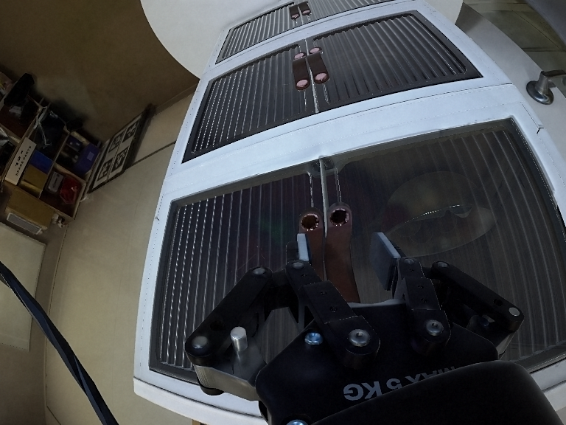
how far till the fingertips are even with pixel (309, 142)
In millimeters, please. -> 101 millimeters
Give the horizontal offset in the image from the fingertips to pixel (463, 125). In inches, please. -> 4.8 inches right
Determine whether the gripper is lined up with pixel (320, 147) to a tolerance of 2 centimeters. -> no
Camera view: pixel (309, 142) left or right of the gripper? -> left
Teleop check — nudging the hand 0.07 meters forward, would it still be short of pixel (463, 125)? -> no
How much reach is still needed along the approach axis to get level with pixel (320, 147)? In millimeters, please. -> 91 millimeters
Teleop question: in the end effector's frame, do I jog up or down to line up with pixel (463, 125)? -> up
